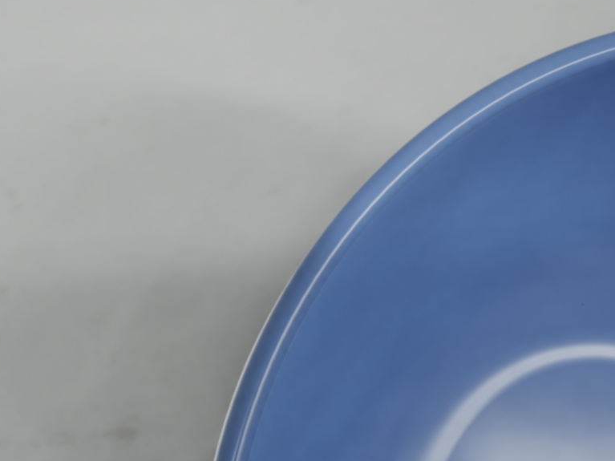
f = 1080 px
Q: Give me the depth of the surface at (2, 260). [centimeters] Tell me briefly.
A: Measured from the camera, the surface at (2, 260) is 20.1 cm away.
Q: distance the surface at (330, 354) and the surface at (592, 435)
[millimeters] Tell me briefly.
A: The 3D distance between the surface at (330, 354) and the surface at (592, 435) comes to 49 mm.
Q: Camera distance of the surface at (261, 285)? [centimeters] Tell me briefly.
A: In this image, the depth of the surface at (261, 285) is roughly 21.1 cm.
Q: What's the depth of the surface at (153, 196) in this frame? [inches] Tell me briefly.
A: The estimated depth of the surface at (153, 196) from the camera is 8.3 in.
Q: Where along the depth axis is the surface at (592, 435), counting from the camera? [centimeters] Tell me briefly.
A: In this image, the depth of the surface at (592, 435) is roughly 17.3 cm.
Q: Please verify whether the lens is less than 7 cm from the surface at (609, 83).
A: No.
